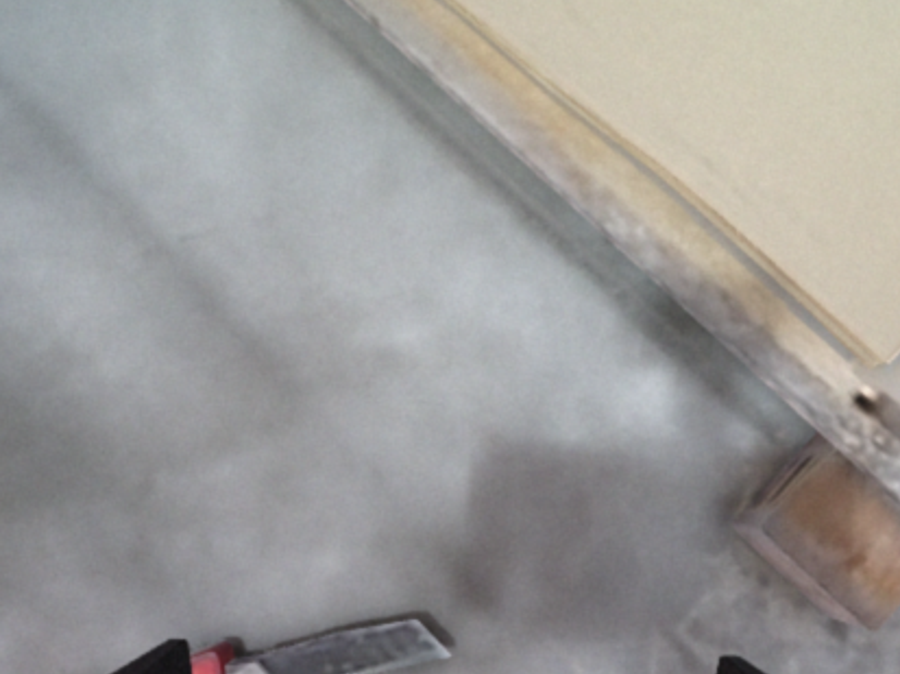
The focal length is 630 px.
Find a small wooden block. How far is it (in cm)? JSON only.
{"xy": [800, 515], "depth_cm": 23.4}
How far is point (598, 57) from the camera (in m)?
0.252
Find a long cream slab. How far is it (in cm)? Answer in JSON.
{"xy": [700, 203], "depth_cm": 24.6}
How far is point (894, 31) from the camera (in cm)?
24.2
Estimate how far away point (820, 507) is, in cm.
23.4
